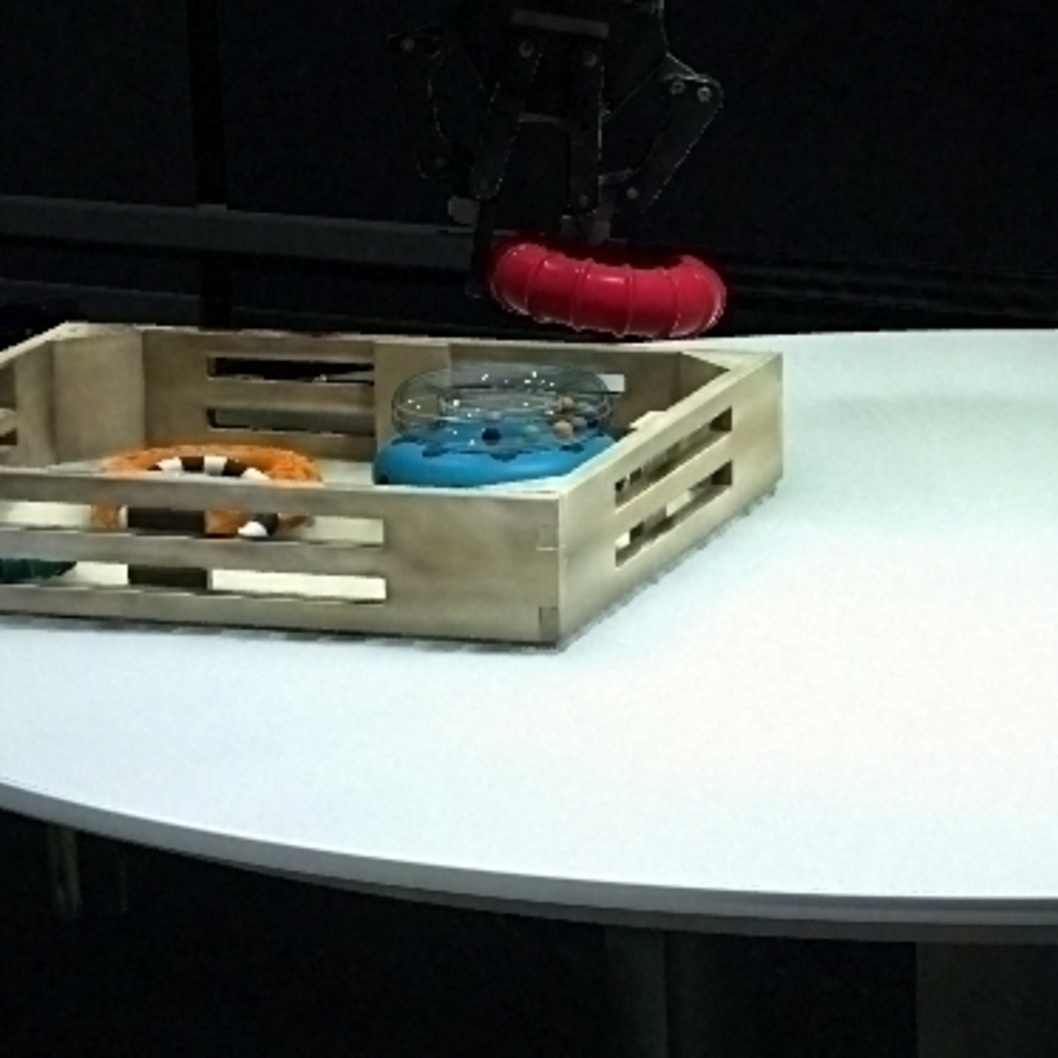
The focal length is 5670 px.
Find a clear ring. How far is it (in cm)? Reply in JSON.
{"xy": [554, 421], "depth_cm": 211.7}
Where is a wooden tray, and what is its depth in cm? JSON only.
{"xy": [401, 560], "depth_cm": 195.6}
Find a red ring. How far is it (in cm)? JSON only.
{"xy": [645, 276], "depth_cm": 222.8}
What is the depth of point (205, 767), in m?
1.801
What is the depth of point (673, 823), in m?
1.719
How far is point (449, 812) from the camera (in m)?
1.738
